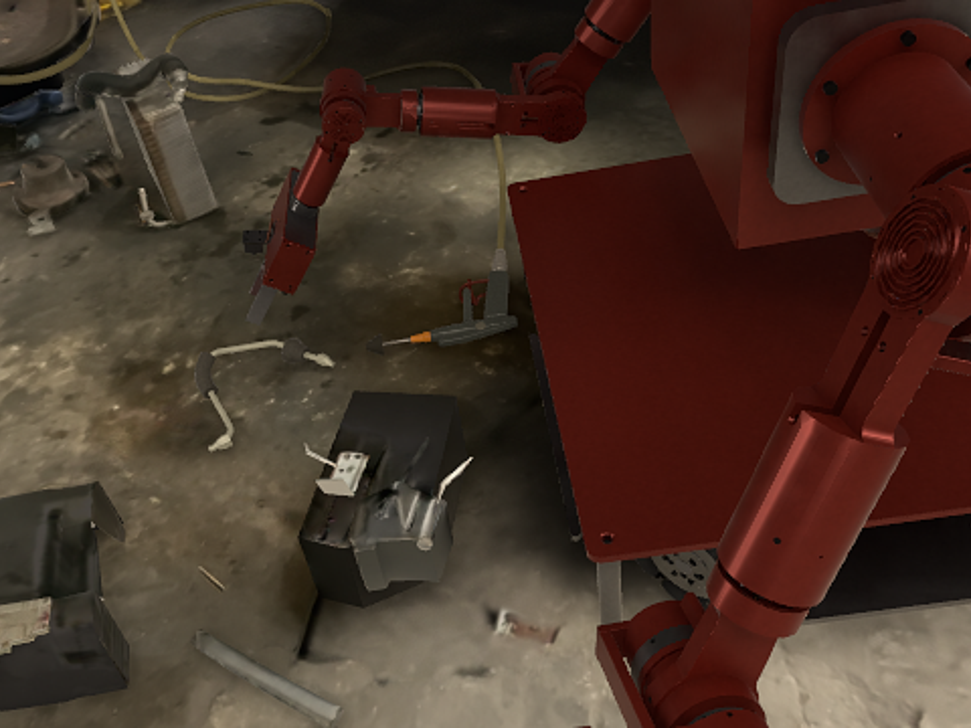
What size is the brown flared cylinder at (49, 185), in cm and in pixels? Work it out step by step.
Physical span: about 13.7 cm
Edges: (16, 185), (89, 185)
Apparent span = 89 - 16 = 73 px
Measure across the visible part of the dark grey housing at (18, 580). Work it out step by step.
Physical span: about 24.7 cm
Edges: (10, 495), (30, 707)
Apparent span = sqrt((30 - 10)^2 + (707 - 495)^2) = 213 px
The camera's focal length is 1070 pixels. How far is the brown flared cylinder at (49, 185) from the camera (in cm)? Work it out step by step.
Distance = focal length * physical span / apparent span = 1070 * 13.7 / 73 = 200.8 cm
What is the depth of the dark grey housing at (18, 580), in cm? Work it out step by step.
Distance = focal length * physical span / apparent span = 1070 * 24.7 / 213 = 124.1 cm
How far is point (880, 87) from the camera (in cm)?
66.6
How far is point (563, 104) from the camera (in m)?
1.283
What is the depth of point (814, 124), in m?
0.711
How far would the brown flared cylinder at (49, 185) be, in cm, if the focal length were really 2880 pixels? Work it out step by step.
Distance = focal length * physical span / apparent span = 2880 * 13.7 / 73 = 540.5 cm
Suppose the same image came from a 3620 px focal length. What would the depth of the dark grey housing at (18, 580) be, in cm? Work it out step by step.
Distance = focal length * physical span / apparent span = 3620 * 24.7 / 213 = 419.8 cm
